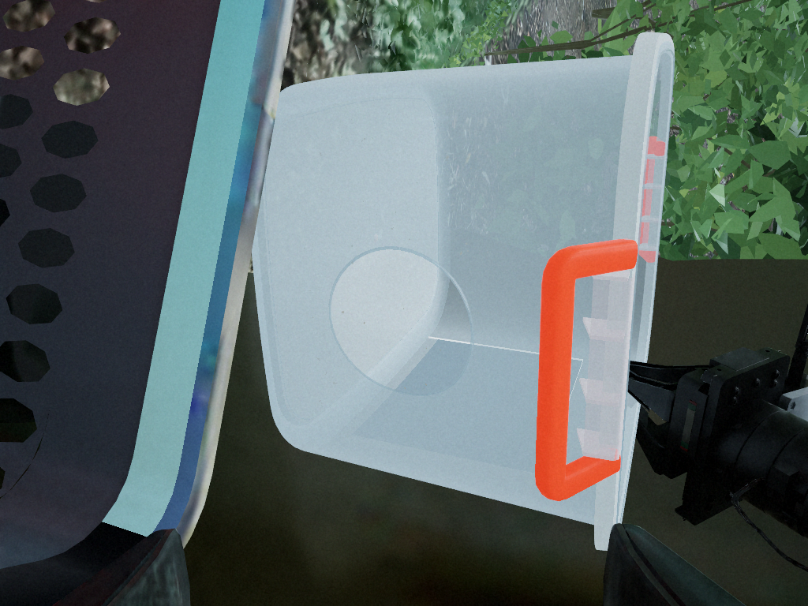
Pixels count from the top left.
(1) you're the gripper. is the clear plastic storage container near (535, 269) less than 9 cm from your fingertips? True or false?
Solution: False
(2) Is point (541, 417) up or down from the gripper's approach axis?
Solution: Down
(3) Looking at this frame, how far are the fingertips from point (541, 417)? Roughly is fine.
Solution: 15 cm
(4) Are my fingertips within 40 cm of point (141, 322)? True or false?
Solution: True
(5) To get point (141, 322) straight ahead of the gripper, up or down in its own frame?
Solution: Down
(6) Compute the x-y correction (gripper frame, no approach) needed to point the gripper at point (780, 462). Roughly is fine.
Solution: Right: 20 cm, then down: 15 cm
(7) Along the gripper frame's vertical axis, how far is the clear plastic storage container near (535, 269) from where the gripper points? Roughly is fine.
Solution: Down: 2 cm
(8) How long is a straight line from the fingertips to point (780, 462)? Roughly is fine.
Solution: 34 cm
